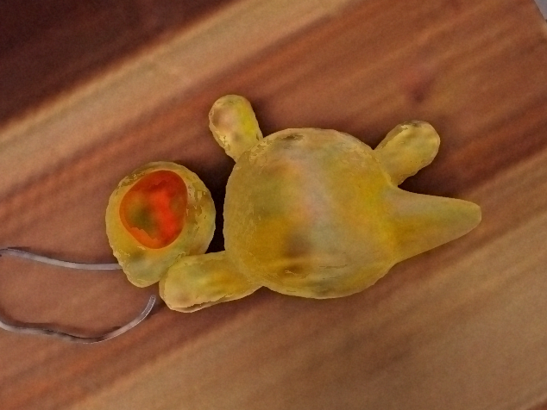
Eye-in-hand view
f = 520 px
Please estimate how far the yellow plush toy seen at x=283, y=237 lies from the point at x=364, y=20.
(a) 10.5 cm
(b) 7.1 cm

b

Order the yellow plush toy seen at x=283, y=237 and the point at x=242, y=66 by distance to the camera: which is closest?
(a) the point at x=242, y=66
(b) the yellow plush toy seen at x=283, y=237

b

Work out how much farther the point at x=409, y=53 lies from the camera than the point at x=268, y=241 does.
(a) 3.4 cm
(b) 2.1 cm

a

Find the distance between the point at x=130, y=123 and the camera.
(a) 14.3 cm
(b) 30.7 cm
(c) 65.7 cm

a

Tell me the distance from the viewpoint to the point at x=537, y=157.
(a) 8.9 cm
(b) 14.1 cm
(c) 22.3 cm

b

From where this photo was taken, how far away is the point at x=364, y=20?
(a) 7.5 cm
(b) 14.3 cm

b

